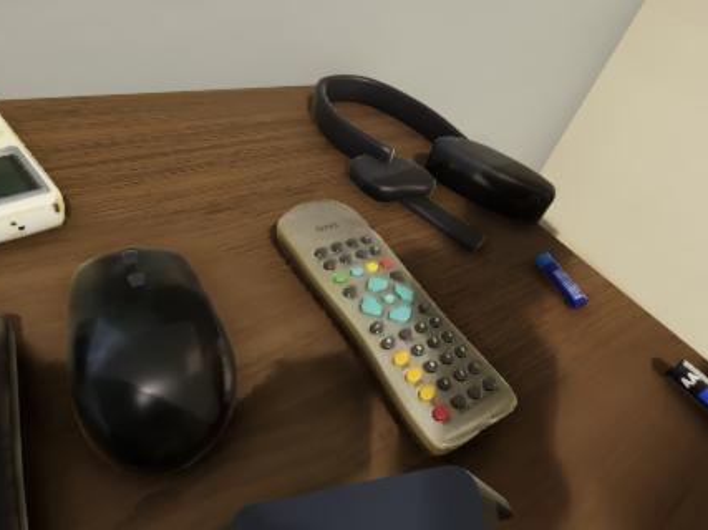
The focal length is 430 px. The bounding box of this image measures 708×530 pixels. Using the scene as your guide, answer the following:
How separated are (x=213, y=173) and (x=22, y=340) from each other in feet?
0.514

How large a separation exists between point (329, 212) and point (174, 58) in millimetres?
228

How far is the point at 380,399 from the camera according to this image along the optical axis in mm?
203

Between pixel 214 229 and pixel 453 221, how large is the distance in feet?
0.544

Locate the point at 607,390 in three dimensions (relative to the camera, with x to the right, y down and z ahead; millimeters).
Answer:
(141, 69, 239)

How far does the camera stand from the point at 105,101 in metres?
0.333

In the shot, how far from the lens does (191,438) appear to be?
0.522ft

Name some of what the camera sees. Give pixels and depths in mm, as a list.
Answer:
- grey remote [354,285]: 218 mm
- cream remote [17,204]: 211 mm
- blue battery [569,293]: 279 mm
- black mouse [131,356]: 153 mm
- black headset [506,179]: 320 mm

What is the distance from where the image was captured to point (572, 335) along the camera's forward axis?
263mm

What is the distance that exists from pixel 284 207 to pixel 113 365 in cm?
16.2

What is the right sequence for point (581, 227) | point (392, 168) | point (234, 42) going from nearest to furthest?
point (392, 168)
point (234, 42)
point (581, 227)

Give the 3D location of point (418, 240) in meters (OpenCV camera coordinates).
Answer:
(0.045, -0.017, 0.296)

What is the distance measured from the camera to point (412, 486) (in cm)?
7.7

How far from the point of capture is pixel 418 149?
39.0cm

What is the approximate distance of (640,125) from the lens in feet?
2.446

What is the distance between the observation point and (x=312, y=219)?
0.815 feet

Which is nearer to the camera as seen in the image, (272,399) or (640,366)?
(272,399)

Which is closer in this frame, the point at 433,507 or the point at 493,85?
the point at 433,507
